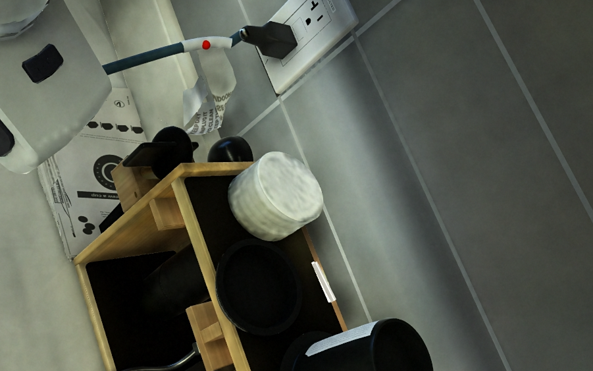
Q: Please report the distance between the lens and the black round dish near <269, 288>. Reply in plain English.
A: The range from the camera to the black round dish near <269, 288> is 443 millimeters.
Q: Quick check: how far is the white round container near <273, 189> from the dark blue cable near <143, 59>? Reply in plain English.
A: The direct distance between the white round container near <273, 189> and the dark blue cable near <143, 59> works out to 145 millimeters.
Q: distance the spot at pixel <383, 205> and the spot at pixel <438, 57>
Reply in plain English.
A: The segment joining the spot at pixel <383, 205> and the spot at pixel <438, 57> has a length of 130 millimeters.
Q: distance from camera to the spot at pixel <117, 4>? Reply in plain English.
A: Relative to the camera, the spot at pixel <117, 4> sits at a depth of 709 millimeters.
